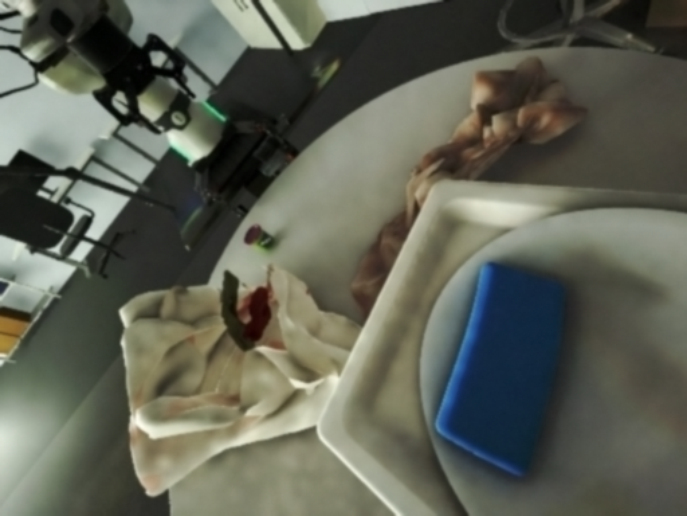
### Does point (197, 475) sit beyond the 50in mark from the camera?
No.

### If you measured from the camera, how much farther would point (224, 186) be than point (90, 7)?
17.5in.

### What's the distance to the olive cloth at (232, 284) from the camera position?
21.8in.

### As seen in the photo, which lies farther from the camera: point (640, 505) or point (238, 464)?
Point (238, 464).

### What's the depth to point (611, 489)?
6.8in.

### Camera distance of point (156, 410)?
17.1in.

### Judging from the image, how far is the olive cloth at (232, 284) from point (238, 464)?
11.4in.

